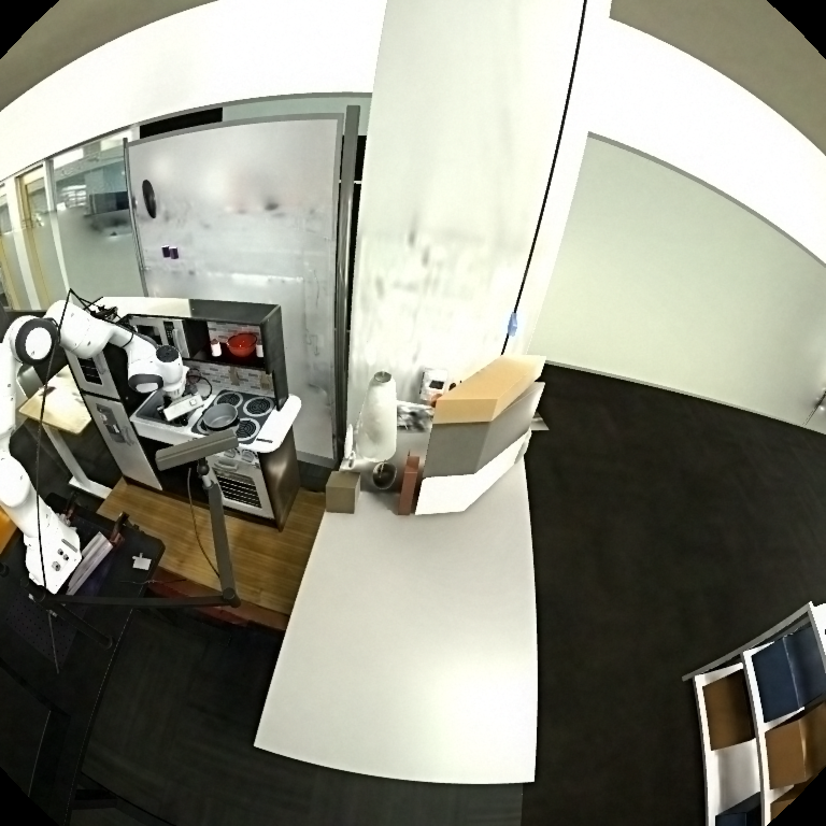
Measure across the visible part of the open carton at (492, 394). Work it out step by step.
Real span ≈ 8.4 cm
Edges: (477, 372), (503, 410)
Span in the image = √((503 - 477)² + (410 - 372)²) = 46 px
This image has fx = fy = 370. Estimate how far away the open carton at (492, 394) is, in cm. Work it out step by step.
Depth = focal length · real span / span in the image = 370 · 8.4 / 46 = 67.6 cm
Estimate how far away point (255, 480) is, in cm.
127.2
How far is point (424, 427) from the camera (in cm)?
100.3
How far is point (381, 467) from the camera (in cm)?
79.8
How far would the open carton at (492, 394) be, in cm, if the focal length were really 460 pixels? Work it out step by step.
Depth = focal length · real span / span in the image = 460 · 8.4 / 46 = 84.0 cm
